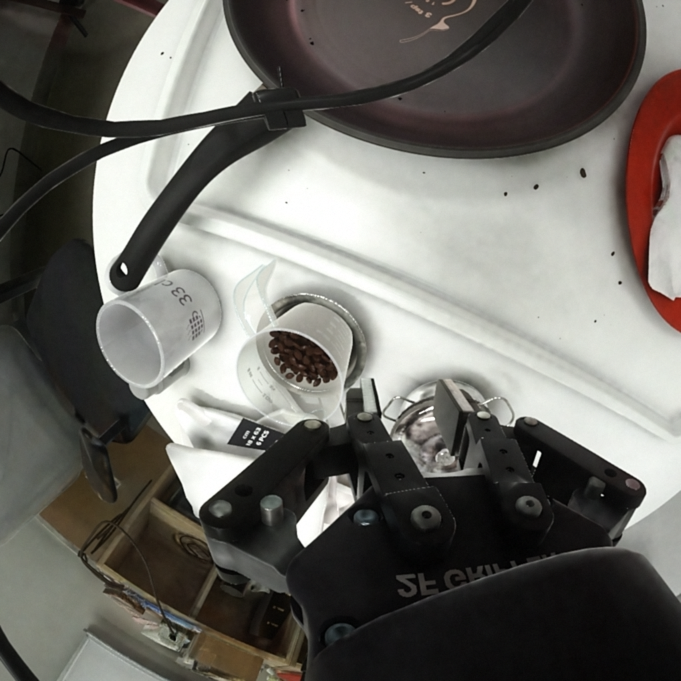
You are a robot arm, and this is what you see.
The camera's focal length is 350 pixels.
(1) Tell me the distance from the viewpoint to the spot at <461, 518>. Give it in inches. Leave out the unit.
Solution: 3.0
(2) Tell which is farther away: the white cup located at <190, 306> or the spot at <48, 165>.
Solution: spot at <48, 165>
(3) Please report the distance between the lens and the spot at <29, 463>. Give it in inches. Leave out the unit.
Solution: 26.9
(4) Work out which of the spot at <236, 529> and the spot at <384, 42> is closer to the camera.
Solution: spot at <236, 529>
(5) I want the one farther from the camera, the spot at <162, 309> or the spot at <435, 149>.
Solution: spot at <162, 309>
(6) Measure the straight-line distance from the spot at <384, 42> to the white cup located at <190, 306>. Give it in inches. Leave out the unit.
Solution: 10.8
